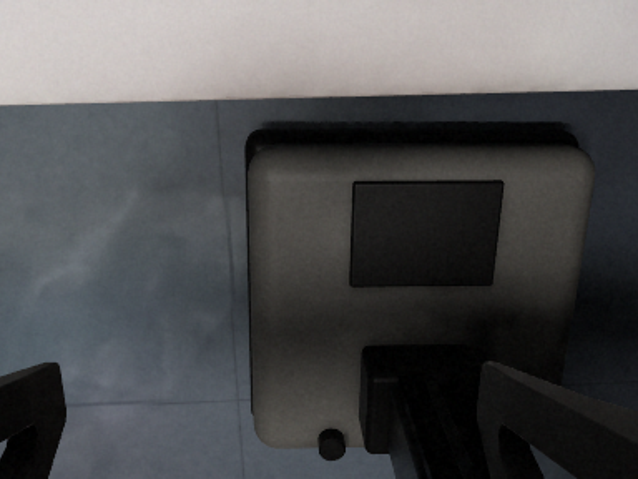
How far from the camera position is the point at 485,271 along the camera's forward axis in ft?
2.91

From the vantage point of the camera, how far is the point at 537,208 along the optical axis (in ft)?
2.85

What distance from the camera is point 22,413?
4.58 inches

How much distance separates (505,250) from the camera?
34.90 inches

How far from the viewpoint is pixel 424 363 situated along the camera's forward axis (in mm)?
874

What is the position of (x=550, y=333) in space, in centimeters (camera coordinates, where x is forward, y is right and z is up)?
(93.5, 33.4, -13.5)

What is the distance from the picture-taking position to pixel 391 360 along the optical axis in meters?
0.88

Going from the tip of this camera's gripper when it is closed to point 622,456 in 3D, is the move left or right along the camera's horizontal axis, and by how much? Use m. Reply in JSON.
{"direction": "right", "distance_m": 0.048}

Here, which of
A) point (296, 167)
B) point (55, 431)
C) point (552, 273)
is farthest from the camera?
point (552, 273)

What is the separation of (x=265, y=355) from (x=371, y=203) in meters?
0.27

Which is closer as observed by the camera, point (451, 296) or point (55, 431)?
point (55, 431)

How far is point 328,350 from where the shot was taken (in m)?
0.92

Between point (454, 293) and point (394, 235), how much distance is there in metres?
0.13

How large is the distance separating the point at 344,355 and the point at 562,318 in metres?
0.32

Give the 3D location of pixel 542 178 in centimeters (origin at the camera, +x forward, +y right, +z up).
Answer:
(85.6, 29.5, 8.0)

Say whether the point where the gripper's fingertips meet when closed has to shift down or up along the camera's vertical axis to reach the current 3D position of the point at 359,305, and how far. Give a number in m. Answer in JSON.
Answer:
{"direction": "down", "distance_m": 0.060}

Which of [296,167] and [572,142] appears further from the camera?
[572,142]

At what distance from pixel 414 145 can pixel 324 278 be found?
0.714 ft

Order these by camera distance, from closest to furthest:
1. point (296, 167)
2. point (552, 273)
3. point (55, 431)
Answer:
point (55, 431) < point (296, 167) < point (552, 273)

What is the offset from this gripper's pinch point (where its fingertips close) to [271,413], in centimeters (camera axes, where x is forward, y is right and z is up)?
(81.5, -6.0, -22.6)

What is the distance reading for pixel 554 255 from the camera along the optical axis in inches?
35.18

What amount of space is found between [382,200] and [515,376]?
73.0 centimetres

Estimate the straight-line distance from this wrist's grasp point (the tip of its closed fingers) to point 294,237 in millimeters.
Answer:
723

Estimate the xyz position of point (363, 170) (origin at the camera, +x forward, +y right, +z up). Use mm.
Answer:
(839, 57, 90)

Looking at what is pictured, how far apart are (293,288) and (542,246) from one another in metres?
0.35

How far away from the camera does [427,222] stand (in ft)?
2.81
